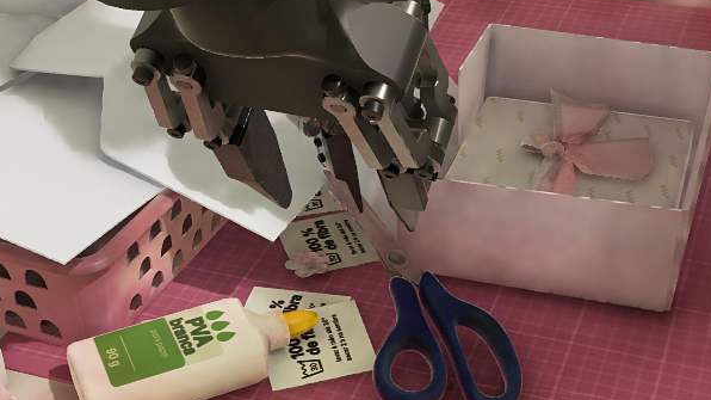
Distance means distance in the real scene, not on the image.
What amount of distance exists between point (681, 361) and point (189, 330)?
0.270m

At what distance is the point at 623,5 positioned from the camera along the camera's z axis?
1120 mm

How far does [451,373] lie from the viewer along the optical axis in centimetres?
71.0

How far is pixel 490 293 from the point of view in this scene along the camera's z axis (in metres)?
0.771

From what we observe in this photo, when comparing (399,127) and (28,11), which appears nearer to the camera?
(399,127)

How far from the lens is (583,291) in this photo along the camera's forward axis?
0.756m

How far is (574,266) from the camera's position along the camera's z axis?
2.452ft

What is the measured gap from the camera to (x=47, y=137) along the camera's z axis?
751 millimetres

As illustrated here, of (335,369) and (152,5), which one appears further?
(335,369)

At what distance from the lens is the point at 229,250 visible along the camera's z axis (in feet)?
2.687

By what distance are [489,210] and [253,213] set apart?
13.6 cm

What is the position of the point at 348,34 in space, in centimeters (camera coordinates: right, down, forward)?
(-0.2, -4.8, 37.5)

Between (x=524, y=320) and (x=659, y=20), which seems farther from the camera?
(x=659, y=20)

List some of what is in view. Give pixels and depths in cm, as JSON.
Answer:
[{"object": "white glue bottle", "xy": [185, 371], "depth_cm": 67.8}, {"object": "blue scissors", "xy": [413, 324], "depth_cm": 70.1}]

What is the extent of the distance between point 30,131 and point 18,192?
8.0 cm

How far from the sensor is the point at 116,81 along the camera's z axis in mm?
792

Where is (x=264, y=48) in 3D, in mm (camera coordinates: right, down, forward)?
(-26, -43, 365)

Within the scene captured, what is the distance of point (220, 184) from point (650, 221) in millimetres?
245
